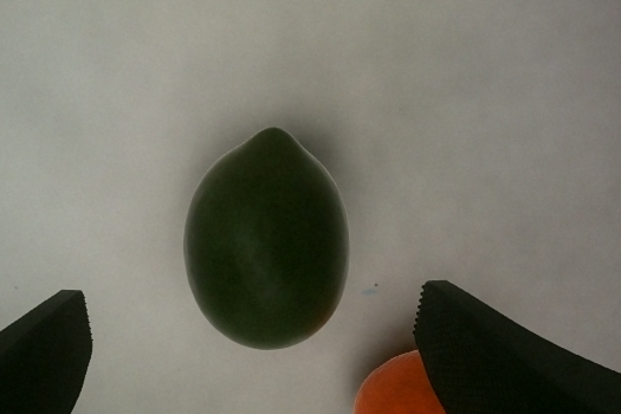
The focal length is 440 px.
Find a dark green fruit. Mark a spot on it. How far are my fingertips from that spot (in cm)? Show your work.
Where the fingertips would meet: at (254, 312), depth ≈ 12.3 cm
Dark green fruit: at (260, 205), depth ≈ 12.2 cm
Ahead = object depth - fingertip depth = 12.2 - 12.3 = -0.1 cm
Right of the fingertips ≈ 0.2 cm
Down from the fingertips ≈ -3.0 cm
Total distance = √(ahead² + right² + down²) = √((-0.1)² + 0.2² + (-3.0)²) = 3.0 cm
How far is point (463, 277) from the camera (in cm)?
19.6
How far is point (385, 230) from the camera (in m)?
0.186
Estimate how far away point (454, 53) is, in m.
0.159
